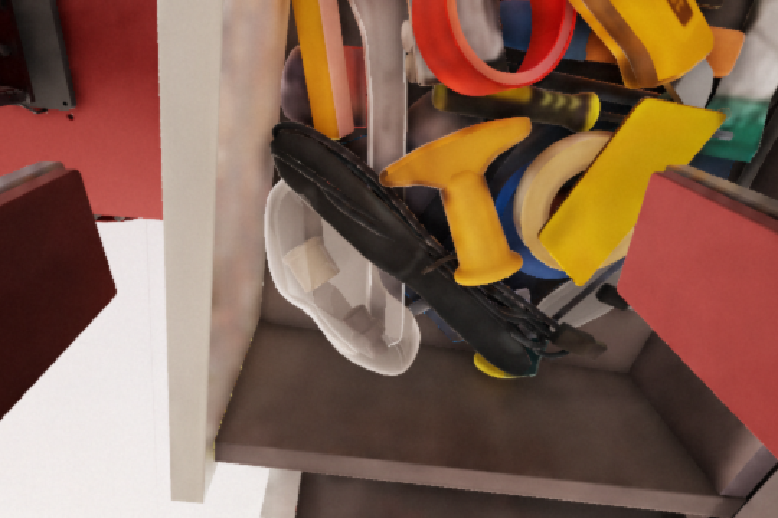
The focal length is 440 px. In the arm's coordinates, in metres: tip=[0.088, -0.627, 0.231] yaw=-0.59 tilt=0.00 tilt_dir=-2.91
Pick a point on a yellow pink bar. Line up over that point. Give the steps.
Yellow pink bar: pixel (330, 56)
Where the gripper would land: (367, 96)
Error right in the image ≈ -0.018 m
Error up in the image ≈ 0.019 m
Image right, in the arm's axes = (cos(yaw), sin(yaw)) = (cos(-0.59), sin(-0.59)) = (0.831, -0.556)
Image up, in the arm's axes = (-sin(yaw), cos(yaw)) = (0.556, 0.831)
Move = error right × image right + error up × image up = -0.018 × (0.831, -0.556) + 0.019 × (0.556, 0.831) = (-0.004, 0.026) m
New position = tip + move = (0.088, -0.627) + (-0.004, 0.026) = (0.084, -0.601) m
Distance to move = √((-0.004)² + 0.026²) = 0.026 m
Lined up before the move (within 0.02 m)? 0.026 ≥ 0.02, so no
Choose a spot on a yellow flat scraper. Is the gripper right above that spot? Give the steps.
Yellow flat scraper: pixel (585, 228)
Where the gripper would land: (367, 96)
Error right in the image ≈ 0.111 m
Error up in the image ≈ -0.056 m
Image right, in the arm's axes = (cos(yaw), sin(yaw)) = (cos(-0.59), sin(-0.59)) = (0.831, -0.556)
Image up, in the arm's axes = (-sin(yaw), cos(yaw)) = (0.556, 0.831)
Move = error right × image right + error up × image up = 0.111 × (0.831, -0.556) + (-0.056) × (0.556, 0.831) = (0.061, -0.108) m
New position = tip + move = (0.088, -0.627) + (0.061, -0.108) = (0.149, -0.735) m
Distance to move = √(0.061² + (-0.108)²) = 0.124 m
Lined up (within 0.02 m)? 0.124 ≥ 0.02, so no
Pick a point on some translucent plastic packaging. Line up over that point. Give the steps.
Translucent plastic packaging: pixel (320, 272)
Where the gripper would land: (367, 96)
Error right in the image ≈ -0.026 m
Error up in the image ≈ -0.089 m
Image right, in the arm's axes = (cos(yaw), sin(yaw)) = (cos(-0.59), sin(-0.59)) = (0.831, -0.556)
Image up, in the arm's axes = (-sin(yaw), cos(yaw)) = (0.556, 0.831)
Move = error right × image right + error up × image up = -0.026 × (0.831, -0.556) + (-0.089) × (0.556, 0.831) = (-0.071, -0.060) m
New position = tip + move = (0.088, -0.627) + (-0.071, -0.060) = (0.017, -0.687) m
Distance to move = √((-0.071)² + (-0.060)²) = 0.093 m
Lined up before the move (within 0.02 m)? 0.093 ≥ 0.02, so no
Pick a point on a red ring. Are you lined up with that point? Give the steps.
Red ring: pixel (438, 55)
Where the gripper would land: (367, 96)
Error right in the image ≈ 0.030 m
Error up in the image ≈ 0.022 m
Image right, in the arm's axes = (cos(yaw), sin(yaw)) = (cos(-0.59), sin(-0.59)) = (0.831, -0.556)
Image up, in the arm's axes = (-sin(yaw), cos(yaw)) = (0.556, 0.831)
Move = error right × image right + error up × image up = 0.030 × (0.831, -0.556) + 0.022 × (0.556, 0.831) = (0.037, 0.002) m
New position = tip + move = (0.088, -0.627) + (0.037, 0.002) = (0.125, -0.625) m
Distance to move = √(0.037² + 0.002²) = 0.037 m
Lined up (within 0.02 m)? 0.037 ≥ 0.02, so no
